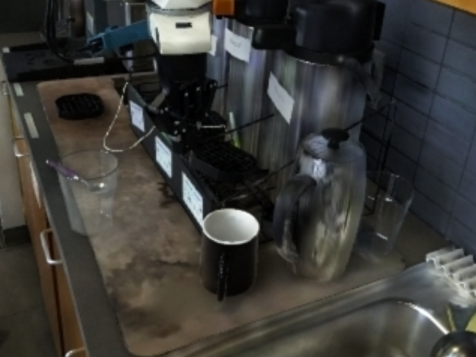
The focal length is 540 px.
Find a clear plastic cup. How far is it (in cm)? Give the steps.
Pixel: (93, 197)
Opposite edges: (87, 150), (87, 235)
Size in pixels = 235 − 150 = 85 px
Physical size ≈ 13.8 cm
Depth = focal length × physical size ÷ size in pixels = 540 × 13.8 ÷ 85 = 87.7 cm
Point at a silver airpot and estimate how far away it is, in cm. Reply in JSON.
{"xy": [337, 87], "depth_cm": 82.0}
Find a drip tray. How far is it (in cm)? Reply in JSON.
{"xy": [210, 171], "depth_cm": 84.6}
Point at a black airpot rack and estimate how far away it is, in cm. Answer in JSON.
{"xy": [153, 144], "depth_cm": 106.2}
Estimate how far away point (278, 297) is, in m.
0.78
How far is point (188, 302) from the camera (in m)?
0.76
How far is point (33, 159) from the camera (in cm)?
106.4
